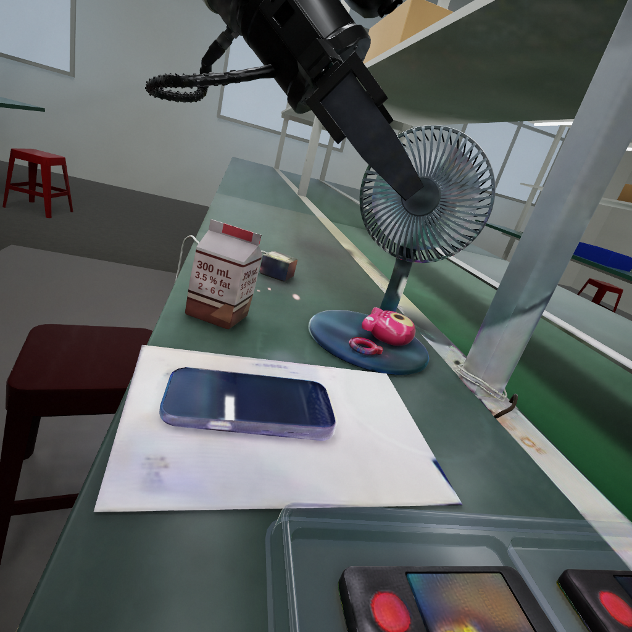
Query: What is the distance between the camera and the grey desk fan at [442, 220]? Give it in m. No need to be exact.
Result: The grey desk fan at [442, 220] sits about 0.54 m away.
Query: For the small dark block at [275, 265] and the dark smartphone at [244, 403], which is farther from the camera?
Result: The more distant is the small dark block.
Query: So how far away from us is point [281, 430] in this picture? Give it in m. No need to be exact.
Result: Estimated at 0.34 m.
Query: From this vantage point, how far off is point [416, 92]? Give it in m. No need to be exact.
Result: Estimated at 1.33 m.
